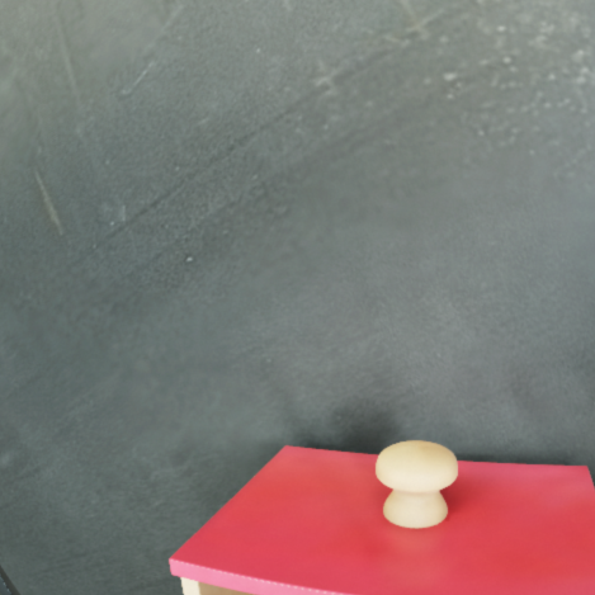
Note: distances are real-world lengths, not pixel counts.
Input: How far apart, point to point, are the spot at 363,194 and the spot at 43,39?
Output: 19.0 cm.
Input: Compute the depth of the spot at 497,397 in camera coordinates.
Output: 20.0 cm.
Input: What's the range from the camera to the spot at 43,39?
Output: 25.5 cm.
Input: How far does the spot at 367,506 lie from the point of view of this shot?
Output: 16.5 cm.
Input: Looking at this photo, what's the depth of the spot at 78,234?
Output: 25.7 cm.
Input: Distance of the spot at 334,464 from the lens?
Output: 19.8 cm.
